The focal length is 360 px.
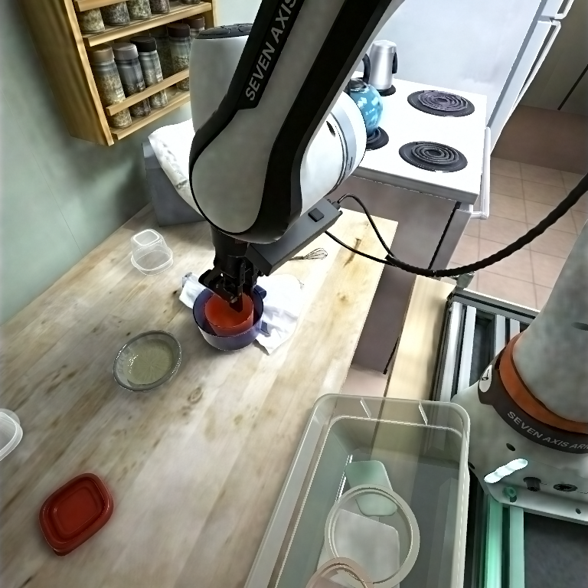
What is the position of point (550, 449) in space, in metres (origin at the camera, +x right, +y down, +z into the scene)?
(0.274, 0.166, 0.388)

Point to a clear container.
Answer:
(148,244)

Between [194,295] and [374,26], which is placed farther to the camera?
[194,295]

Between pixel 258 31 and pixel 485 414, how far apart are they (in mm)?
444

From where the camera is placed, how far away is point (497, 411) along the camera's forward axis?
1.335 ft

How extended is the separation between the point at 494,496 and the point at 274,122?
1.586 ft

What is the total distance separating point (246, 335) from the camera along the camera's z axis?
537 millimetres

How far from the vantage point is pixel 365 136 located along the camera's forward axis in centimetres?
34.0

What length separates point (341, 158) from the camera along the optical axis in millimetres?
313

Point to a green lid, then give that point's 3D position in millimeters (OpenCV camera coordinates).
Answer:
(362, 475), at (92, 244, 487)

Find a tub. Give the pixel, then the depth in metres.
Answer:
[413,537], 0.408 metres

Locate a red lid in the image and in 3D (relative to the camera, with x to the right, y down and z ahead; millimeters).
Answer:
(64,527), at (-248, 253, 394)

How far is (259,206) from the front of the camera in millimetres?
260

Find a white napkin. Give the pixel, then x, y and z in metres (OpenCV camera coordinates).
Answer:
(285, 313), at (-0.013, 0.032, 0.599)

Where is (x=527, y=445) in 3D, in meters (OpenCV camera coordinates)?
(0.254, 0.164, 0.395)

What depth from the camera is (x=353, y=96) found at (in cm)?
99.0

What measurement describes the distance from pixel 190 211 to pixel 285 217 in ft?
1.760

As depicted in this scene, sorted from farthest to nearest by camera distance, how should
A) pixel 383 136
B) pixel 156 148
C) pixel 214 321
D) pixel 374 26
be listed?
pixel 383 136 → pixel 156 148 → pixel 214 321 → pixel 374 26

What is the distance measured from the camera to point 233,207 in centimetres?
26.4

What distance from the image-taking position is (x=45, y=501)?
404 mm

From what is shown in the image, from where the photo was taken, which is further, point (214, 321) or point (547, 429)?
point (214, 321)

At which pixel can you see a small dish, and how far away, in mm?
[156,360], 535 mm

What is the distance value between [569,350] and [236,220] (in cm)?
31.0
